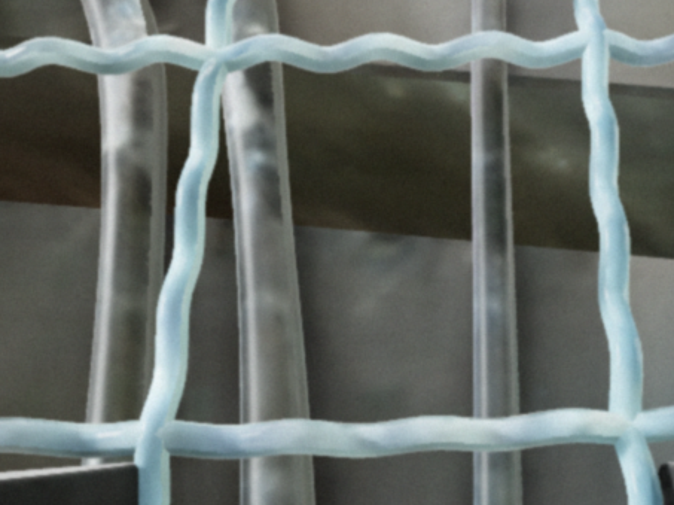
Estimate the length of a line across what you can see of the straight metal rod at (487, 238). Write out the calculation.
True span ≈ 1.0 cm
Edge pixels: (473, 238), (513, 238)
Span in pixels = 513 - 473 = 40 px
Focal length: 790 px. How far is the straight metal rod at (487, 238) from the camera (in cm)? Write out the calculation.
Depth = focal length × true span / span in pixels = 790 × 1.0 / 40 = 19.8 cm
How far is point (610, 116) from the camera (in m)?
0.081
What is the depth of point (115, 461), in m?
0.168
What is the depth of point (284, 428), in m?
0.066
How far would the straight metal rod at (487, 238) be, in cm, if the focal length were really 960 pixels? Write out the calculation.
Depth = focal length × true span / span in pixels = 960 × 1.0 / 40 = 24.0 cm
